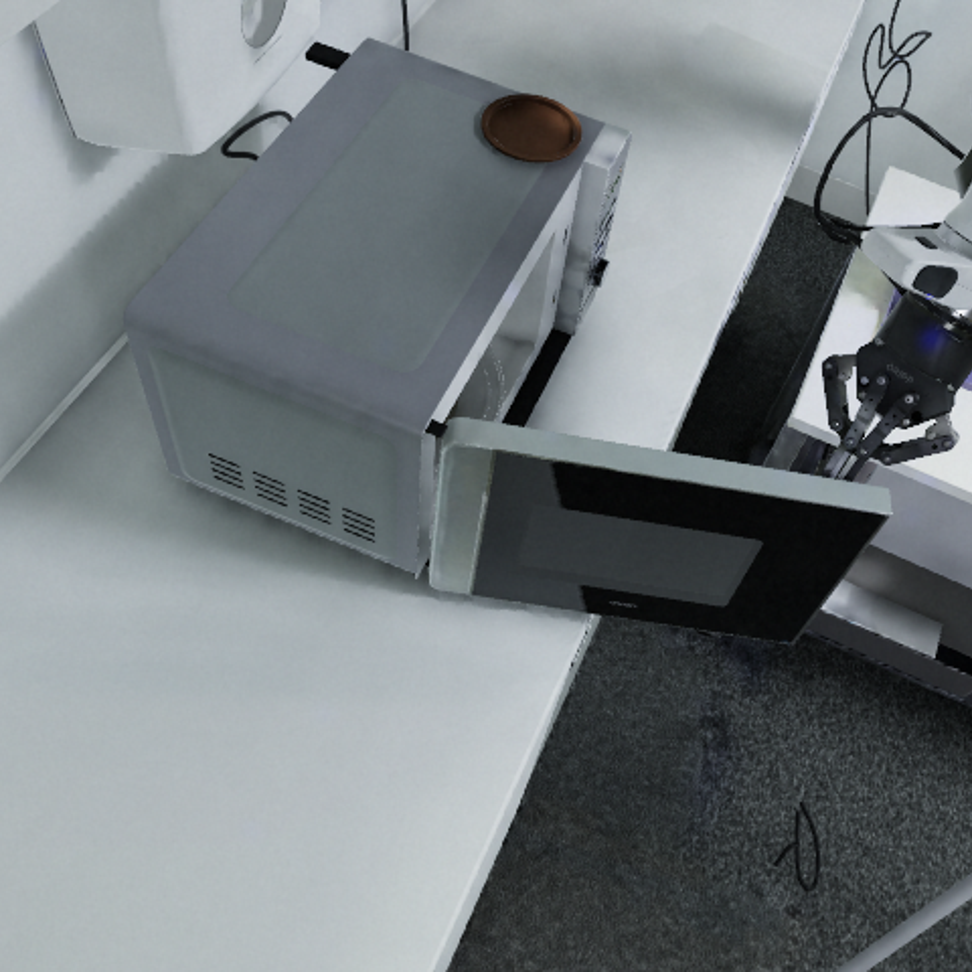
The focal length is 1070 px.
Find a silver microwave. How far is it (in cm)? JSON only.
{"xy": [450, 254], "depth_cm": 93.4}
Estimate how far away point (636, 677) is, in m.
2.01
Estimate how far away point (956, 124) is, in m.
2.50
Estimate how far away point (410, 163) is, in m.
0.99
